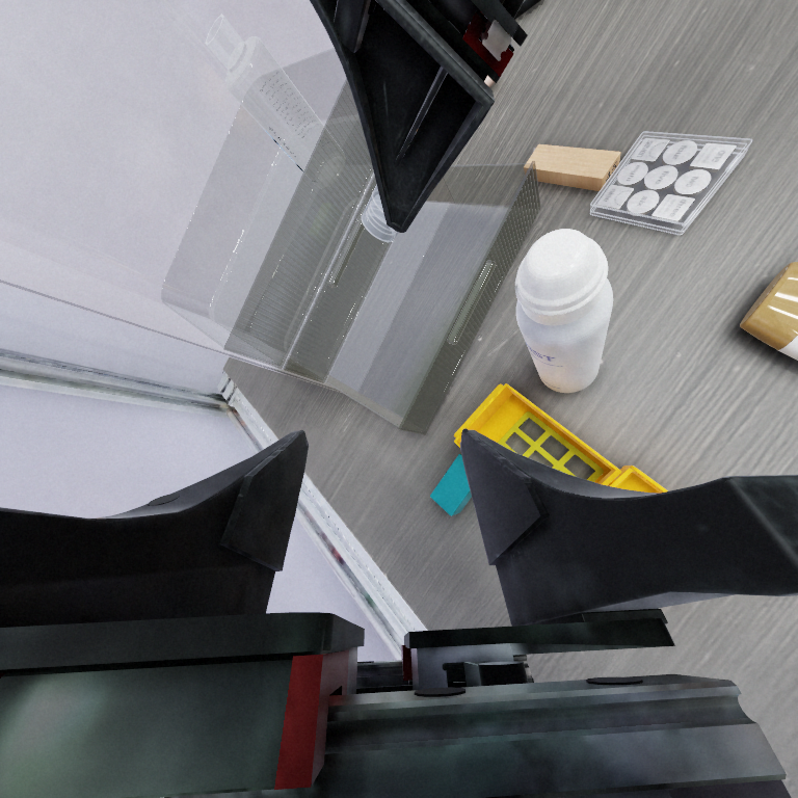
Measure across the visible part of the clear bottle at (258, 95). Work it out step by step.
Physical span ≈ 3.8 cm
Opposite edges: (243, 107), (286, 74)
Apparent span = √((286 − 243)² + (107 − 74)²) = 54 px
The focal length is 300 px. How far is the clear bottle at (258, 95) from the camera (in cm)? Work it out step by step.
Depth = focal length × physical span / apparent span = 300 × 3.8 / 54 = 21.1 cm
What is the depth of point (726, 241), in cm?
20.8
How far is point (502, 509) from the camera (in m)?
0.105
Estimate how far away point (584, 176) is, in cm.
25.2
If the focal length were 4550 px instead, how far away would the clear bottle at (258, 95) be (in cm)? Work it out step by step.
Depth = focal length × physical span / apparent span = 4550 × 3.8 / 54 = 320.2 cm
